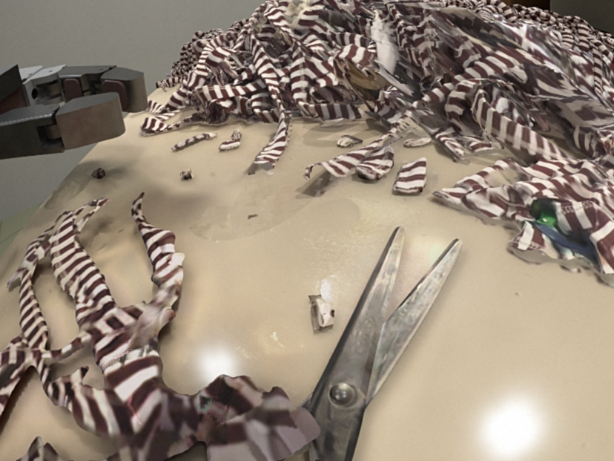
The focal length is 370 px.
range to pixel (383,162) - 238 millimetres
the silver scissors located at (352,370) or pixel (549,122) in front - the silver scissors located at (352,370)
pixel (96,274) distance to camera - 180 millimetres
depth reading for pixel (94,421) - 107 millimetres
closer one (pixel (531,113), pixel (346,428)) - pixel (346,428)
